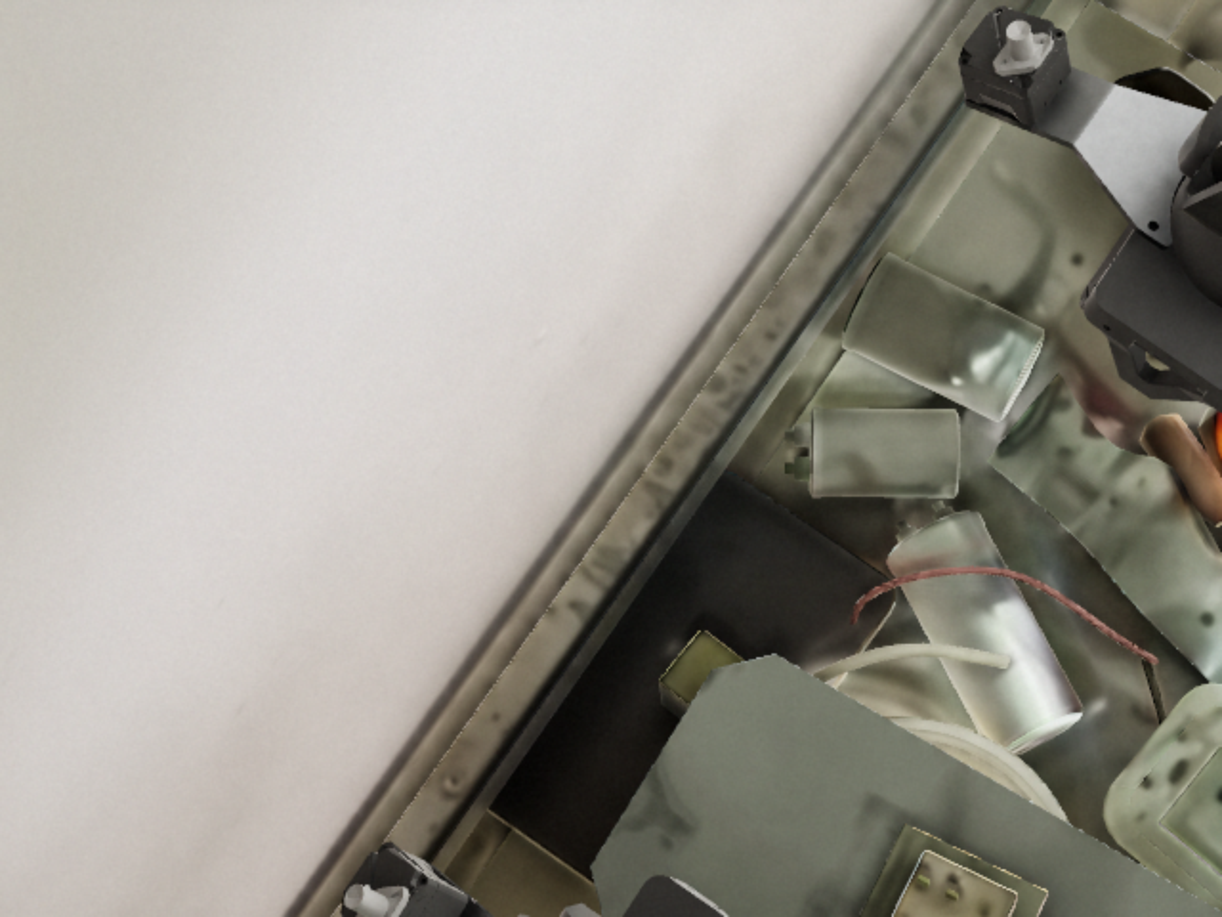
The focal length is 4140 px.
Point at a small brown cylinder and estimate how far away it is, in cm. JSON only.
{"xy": [1201, 488], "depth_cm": 147.6}
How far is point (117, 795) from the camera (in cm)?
113.0
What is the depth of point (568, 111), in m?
1.142
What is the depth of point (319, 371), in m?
1.071
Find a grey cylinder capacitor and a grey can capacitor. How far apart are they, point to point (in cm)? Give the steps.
Grey cylinder capacitor: at (909, 469), depth ~ 147.0 cm
Grey can capacitor: at (888, 319), depth ~ 147.9 cm
Gap in the image plane ~ 5.4 cm
Depth gap = 147.9 - 147.0 = 0.9 cm
Total distance = sqrt(gap in the image plane**2 + depth gap**2) = sqrt(5.4**2 + 0.9**2) = 5.5 cm
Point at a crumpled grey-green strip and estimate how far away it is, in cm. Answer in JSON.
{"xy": [1186, 604], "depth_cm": 146.7}
